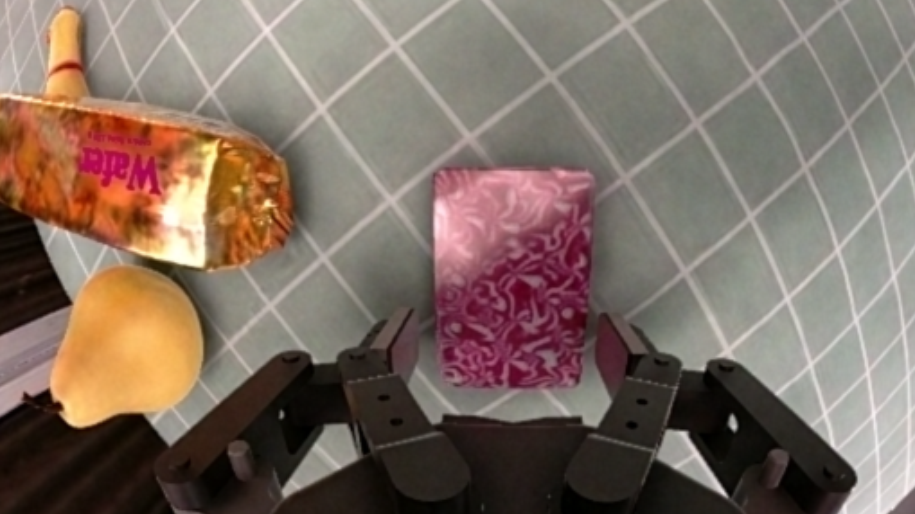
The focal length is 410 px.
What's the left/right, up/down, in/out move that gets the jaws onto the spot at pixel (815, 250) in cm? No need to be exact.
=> The fingertips need to go 14cm right, 3cm up and 1cm forward.
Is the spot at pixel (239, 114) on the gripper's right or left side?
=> That's left.
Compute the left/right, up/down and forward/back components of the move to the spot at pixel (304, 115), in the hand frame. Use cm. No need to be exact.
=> The move is 8cm left, 8cm up and 1cm forward.
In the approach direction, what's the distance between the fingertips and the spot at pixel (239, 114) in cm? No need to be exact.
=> Roughly 1cm.
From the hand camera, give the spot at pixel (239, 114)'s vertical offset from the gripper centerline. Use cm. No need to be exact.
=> 9cm up in the wrist view.
